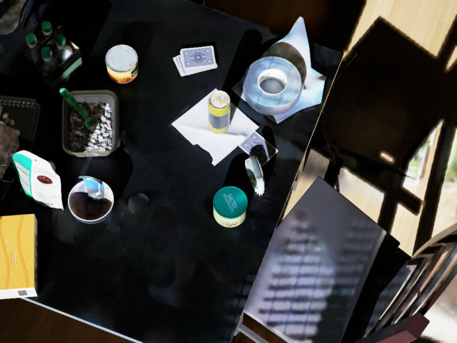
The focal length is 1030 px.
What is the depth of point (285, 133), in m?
2.721
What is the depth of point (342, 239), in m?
2.913
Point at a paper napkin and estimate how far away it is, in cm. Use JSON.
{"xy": [194, 127], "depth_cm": 271.9}
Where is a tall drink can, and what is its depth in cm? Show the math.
Location: (217, 101)
Endpoints: (208, 111), (230, 112)
Apparent size = sqrt((230 - 208)^2 + (112 - 111)^2) = 22 px
Physical size ≈ 5.7 cm
Depth = focal length * physical size / apparent size = 1030 * 5.7 / 22 = 266.9 cm
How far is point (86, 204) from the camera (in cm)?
261.9
